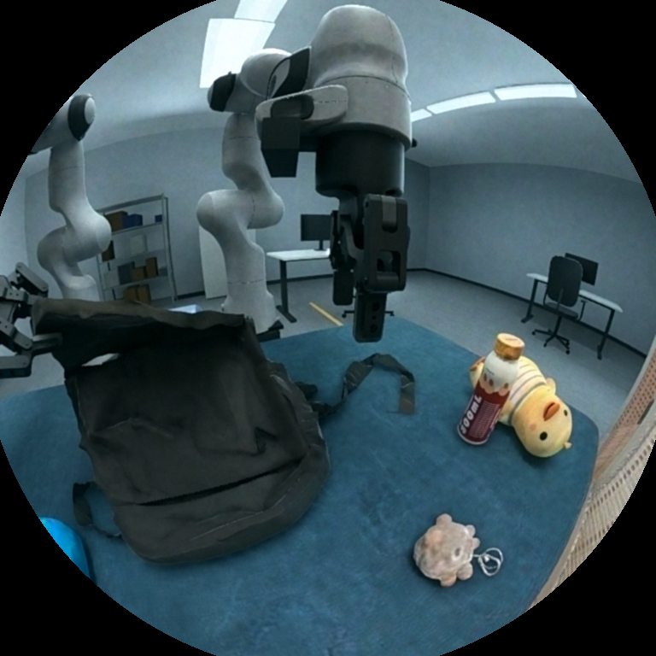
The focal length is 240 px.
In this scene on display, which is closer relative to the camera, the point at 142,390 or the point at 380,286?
the point at 380,286

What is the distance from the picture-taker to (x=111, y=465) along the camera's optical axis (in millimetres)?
162

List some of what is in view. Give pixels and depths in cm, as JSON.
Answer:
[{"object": "drink bottle", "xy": [489, 401], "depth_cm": 25.2}, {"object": "beige plush keychain", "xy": [446, 537], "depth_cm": 13.8}, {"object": "dark backpack", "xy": [177, 404], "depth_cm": 24.1}]

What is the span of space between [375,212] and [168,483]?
0.333 meters

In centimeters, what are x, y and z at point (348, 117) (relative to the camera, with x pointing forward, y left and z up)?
(12.0, -1.5, 14.6)

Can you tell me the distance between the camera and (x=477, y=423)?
272 millimetres

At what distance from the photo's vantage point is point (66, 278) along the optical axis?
32.5cm

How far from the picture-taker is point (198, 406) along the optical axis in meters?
0.249

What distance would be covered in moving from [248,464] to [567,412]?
436 mm

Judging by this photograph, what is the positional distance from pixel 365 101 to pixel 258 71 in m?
0.334

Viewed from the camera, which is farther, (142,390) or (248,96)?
(248,96)

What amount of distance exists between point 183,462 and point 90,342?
0.596 feet

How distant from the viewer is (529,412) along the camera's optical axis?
24.7cm

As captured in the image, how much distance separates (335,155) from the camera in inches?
5.57

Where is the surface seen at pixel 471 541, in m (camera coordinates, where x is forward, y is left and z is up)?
(0.130, -0.136, -0.202)

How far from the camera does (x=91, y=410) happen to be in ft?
0.558

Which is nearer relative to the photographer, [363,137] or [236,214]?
[363,137]

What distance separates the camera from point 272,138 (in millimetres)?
116
